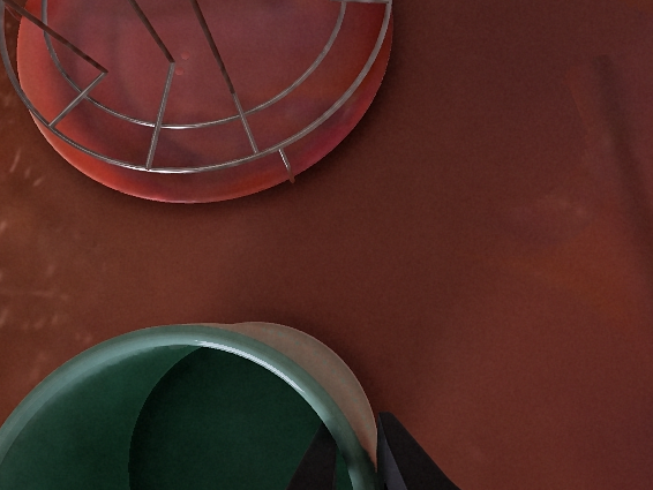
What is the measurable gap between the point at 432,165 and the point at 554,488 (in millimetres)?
144

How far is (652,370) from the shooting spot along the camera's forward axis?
19.4cm

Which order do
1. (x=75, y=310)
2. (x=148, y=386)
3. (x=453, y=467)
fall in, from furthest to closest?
(x=75, y=310) → (x=453, y=467) → (x=148, y=386)

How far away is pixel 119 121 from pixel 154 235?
61mm

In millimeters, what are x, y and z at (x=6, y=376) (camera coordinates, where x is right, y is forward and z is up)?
(-139, 202, -57)

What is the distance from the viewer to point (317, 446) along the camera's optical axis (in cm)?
9.1

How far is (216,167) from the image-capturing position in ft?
0.612

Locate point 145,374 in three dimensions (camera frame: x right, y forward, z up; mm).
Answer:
(-58, 149, -41)

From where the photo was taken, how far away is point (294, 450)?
0.179 metres

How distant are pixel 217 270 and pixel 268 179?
0.154ft

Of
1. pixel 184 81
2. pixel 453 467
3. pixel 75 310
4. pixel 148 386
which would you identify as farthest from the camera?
pixel 184 81

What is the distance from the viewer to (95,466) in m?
0.142

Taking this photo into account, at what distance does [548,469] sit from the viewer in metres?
0.186

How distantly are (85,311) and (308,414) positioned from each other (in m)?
0.110

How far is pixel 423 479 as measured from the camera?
7.3cm

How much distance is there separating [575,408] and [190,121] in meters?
0.213

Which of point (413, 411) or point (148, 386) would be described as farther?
point (413, 411)

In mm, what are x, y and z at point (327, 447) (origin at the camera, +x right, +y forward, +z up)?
(0, 91, -39)

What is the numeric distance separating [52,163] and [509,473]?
0.810 ft

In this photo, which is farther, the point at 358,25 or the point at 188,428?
the point at 358,25

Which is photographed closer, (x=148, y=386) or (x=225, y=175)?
(x=148, y=386)

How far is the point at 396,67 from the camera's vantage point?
0.233 metres

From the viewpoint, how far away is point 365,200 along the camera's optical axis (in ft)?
0.709
